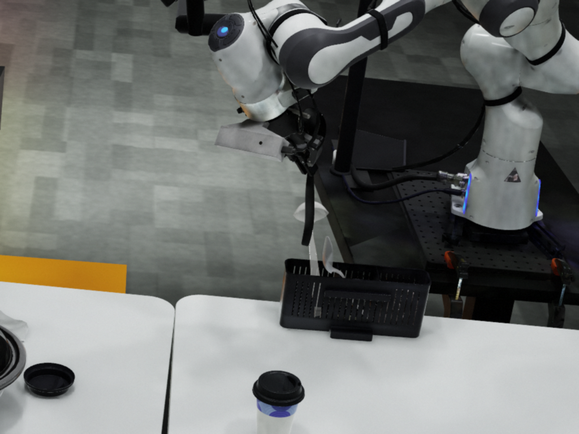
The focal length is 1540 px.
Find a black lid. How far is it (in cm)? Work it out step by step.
Position in the image: (60, 376)
Opposite edges: (24, 379), (74, 379)
Size in the image = 74 - 24 = 50 px
Real size ~ 7.9 cm
Distance from the camera = focal length * real size / size in the image = 1540 * 7.9 / 50 = 243.3 cm
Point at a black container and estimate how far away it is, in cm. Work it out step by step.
Position in the image: (298, 285)
Opposite edges: (281, 295), (425, 307)
Size in the image = sqrt((425 - 281)**2 + (307 - 295)**2) = 144 px
Real size ~ 26.0 cm
Distance from the camera = focal length * real size / size in the image = 1540 * 26.0 / 144 = 278.1 cm
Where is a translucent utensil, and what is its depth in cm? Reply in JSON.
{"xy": [325, 257], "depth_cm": 268.0}
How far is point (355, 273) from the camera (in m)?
2.780
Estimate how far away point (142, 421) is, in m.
2.432
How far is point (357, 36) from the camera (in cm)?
242.6
